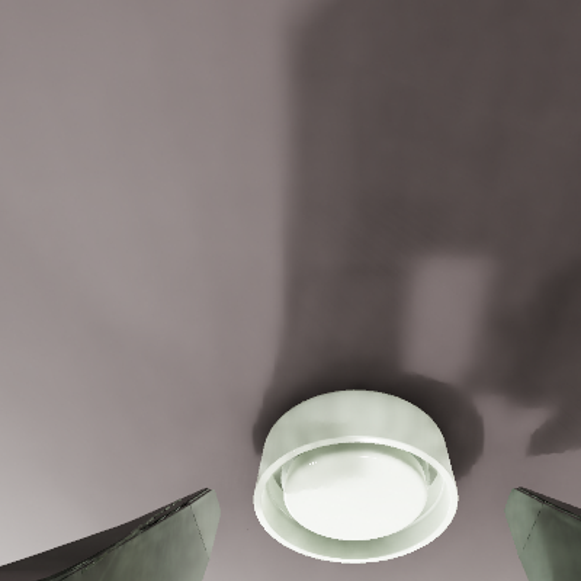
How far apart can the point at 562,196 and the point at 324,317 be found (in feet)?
0.207

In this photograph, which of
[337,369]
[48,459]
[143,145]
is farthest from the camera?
[48,459]

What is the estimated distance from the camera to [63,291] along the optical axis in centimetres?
11.9

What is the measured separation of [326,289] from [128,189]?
50 millimetres

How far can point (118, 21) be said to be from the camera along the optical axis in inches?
3.56

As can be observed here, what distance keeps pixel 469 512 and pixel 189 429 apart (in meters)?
0.107

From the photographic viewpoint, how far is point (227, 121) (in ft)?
0.313

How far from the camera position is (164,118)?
0.318ft

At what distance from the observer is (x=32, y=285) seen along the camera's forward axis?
119mm

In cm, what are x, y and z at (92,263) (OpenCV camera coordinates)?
(-4.7, -0.5, 11.4)

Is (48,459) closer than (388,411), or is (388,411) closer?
(388,411)

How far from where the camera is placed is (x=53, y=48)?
94mm

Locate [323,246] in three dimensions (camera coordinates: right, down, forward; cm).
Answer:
(0.9, -1.0, 10.4)

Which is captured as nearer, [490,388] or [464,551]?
[490,388]

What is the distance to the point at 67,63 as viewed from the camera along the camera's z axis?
0.095 m

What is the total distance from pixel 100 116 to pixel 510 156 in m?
0.086

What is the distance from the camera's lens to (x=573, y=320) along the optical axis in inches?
4.11

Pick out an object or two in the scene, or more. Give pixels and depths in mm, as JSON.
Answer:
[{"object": "white round cup lid", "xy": [327, 500], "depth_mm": 121}]
